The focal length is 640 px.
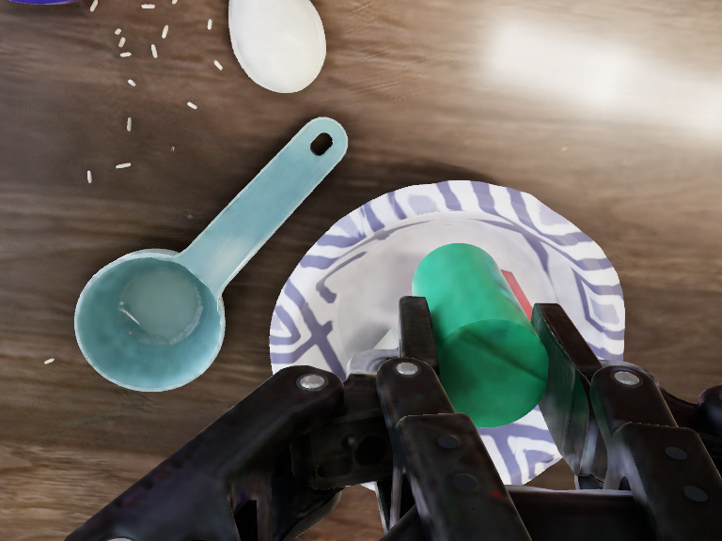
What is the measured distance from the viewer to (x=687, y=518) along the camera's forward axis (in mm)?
82

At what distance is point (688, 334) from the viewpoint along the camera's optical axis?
306mm

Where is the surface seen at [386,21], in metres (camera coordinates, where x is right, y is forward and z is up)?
(0.010, 0.260, 0.101)

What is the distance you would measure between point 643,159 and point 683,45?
0.05 m

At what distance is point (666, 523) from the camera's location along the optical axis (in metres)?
0.08

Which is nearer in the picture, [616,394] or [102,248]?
[616,394]

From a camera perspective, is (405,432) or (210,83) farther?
(210,83)

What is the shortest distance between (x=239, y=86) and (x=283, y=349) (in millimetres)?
112

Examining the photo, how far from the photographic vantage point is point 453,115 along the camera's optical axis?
27.2cm

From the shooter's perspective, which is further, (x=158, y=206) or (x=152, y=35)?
(x=158, y=206)

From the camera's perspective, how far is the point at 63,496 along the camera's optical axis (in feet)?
1.13

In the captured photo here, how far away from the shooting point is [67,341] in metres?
0.31

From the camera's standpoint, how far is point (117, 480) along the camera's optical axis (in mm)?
341

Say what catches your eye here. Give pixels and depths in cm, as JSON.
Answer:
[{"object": "teal measuring scoop", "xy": [179, 319], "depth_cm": 30.2}, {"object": "spoon", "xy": [271, 38], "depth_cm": 25.0}]

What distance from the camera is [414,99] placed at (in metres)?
0.27

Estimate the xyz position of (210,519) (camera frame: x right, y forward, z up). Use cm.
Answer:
(-2.0, 8.5, -3.3)

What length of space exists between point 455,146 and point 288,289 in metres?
0.09

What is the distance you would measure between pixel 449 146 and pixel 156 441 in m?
0.21
